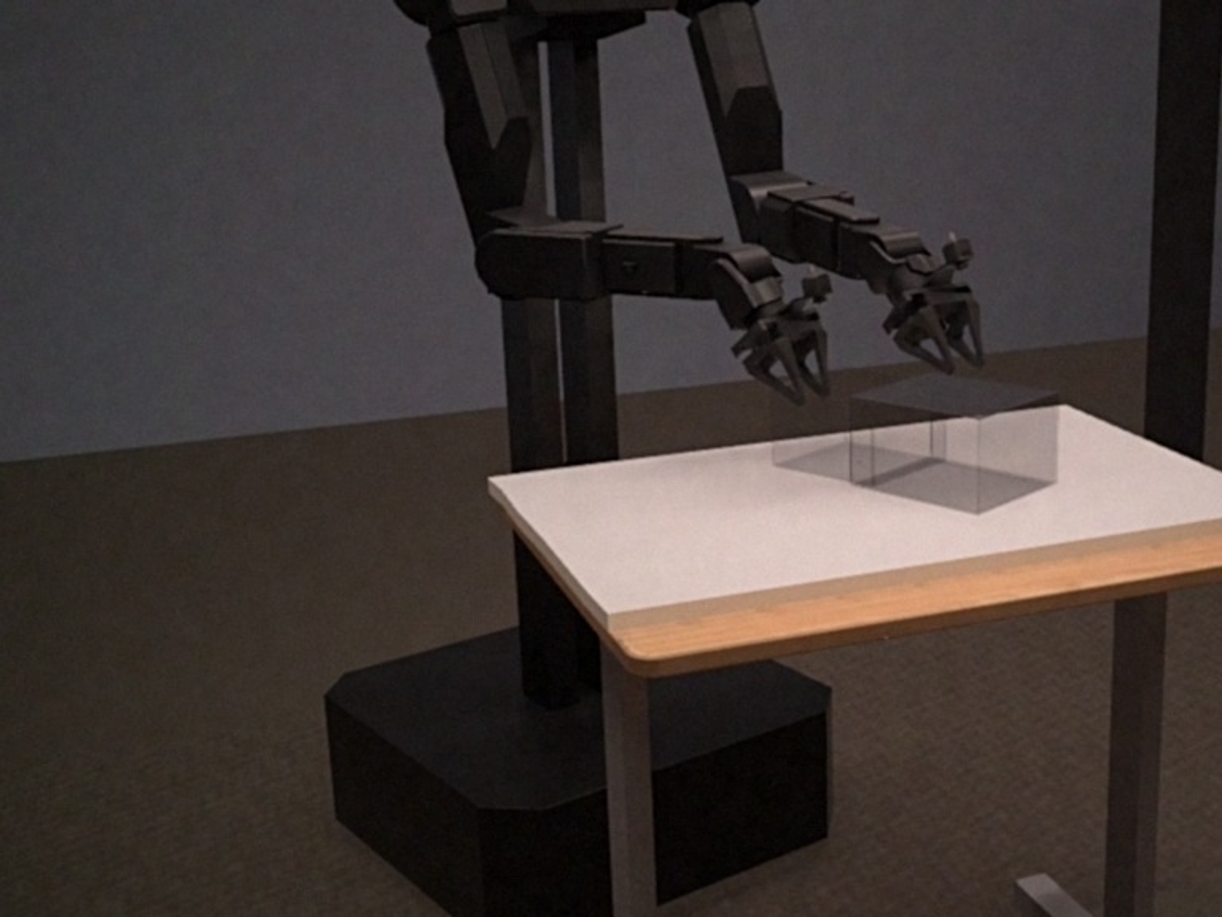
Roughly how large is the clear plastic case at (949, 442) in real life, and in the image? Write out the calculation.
Real span ≈ 24.2 cm
Endpoints: (849, 427), (1057, 458)
Span in the image = sqrt((1057 - 849)^2 + (458 - 427)^2) = 210 px
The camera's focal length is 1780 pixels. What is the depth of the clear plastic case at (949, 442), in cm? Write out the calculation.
Depth = focal length * real span / span in the image = 1780 * 24.2 / 210 = 205.1 cm
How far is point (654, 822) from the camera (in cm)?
246.5
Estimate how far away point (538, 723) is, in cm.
259.8
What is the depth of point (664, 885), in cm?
250.0
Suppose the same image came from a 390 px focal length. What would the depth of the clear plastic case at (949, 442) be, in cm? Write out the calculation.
Depth = focal length * real span / span in the image = 390 * 24.2 / 210 = 44.9 cm
